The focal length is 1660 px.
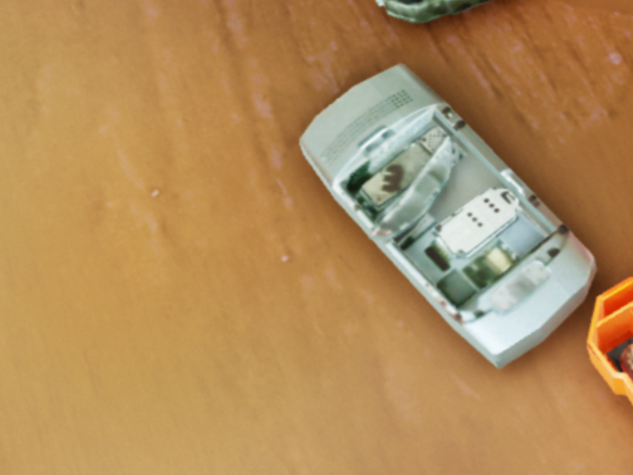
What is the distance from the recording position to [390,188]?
546mm

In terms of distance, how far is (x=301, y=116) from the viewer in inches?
22.81

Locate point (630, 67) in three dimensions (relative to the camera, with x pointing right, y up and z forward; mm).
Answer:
(107, 58, 562)

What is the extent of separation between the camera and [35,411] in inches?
21.64

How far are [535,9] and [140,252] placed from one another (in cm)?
16.1

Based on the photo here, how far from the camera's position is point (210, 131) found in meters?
0.584

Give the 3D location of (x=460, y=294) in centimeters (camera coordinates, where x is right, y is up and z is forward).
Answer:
(4.6, -1.8, 52.7)

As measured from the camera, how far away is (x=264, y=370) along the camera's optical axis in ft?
1.771

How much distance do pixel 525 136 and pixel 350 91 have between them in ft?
0.199

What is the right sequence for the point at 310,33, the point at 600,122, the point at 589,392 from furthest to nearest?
1. the point at 310,33
2. the point at 600,122
3. the point at 589,392

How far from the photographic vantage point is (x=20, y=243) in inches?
22.81

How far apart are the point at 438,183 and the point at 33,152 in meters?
0.152

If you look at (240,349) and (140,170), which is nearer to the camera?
(240,349)

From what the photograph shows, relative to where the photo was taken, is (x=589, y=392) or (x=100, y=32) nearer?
(x=589, y=392)

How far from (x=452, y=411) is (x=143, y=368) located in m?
0.104

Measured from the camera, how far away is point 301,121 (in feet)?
1.898

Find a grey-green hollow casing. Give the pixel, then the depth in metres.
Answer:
(471, 268), 0.530 metres

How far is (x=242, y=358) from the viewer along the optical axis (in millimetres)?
543
